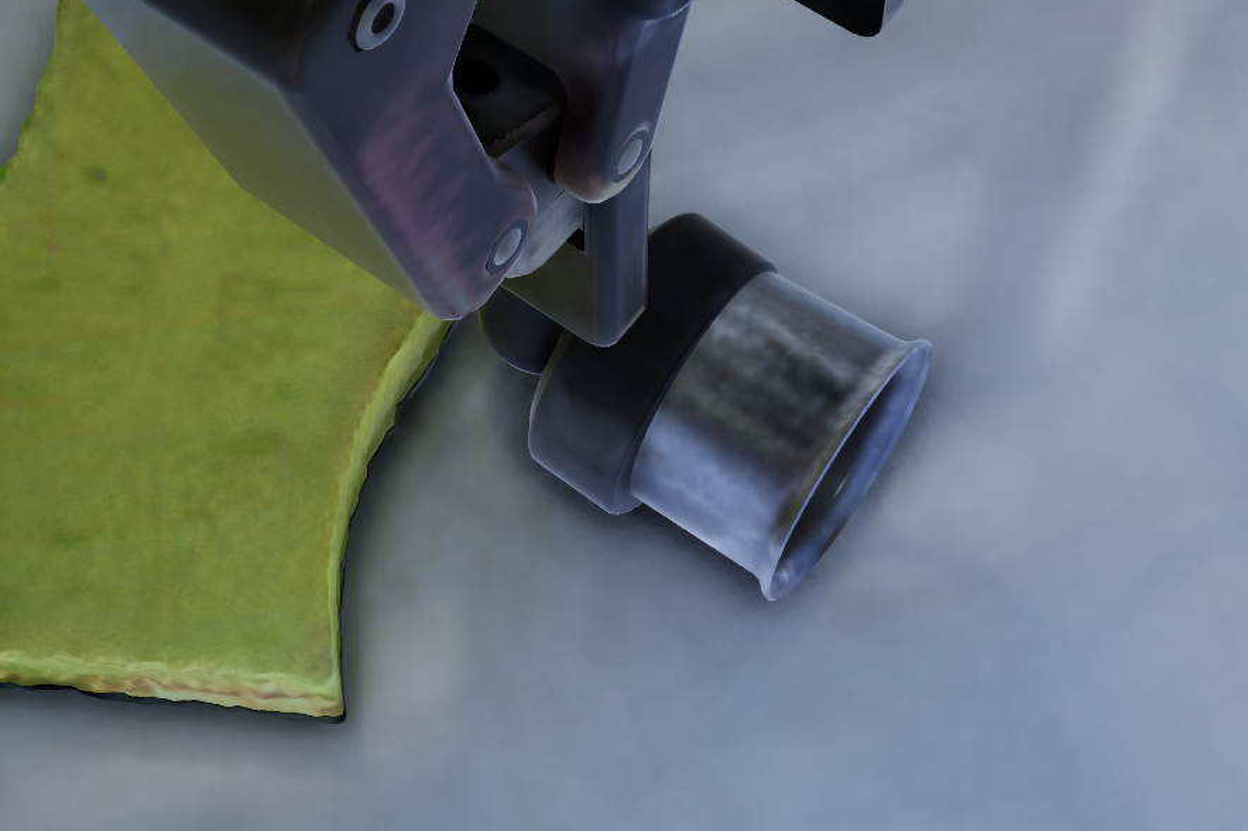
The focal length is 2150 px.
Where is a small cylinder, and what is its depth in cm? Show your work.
Location: (739, 463)
Opposite edges: (610, 513), (757, 251)
Span in the image = √((757 − 610)² + (513 − 251)²) = 300 px
True span ≈ 4.2 cm
Depth = focal length × true span ÷ span in the image = 2150 × 4.2 ÷ 300 = 30.1 cm
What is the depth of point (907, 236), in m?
0.34
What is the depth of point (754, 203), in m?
0.34
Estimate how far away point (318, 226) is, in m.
0.19
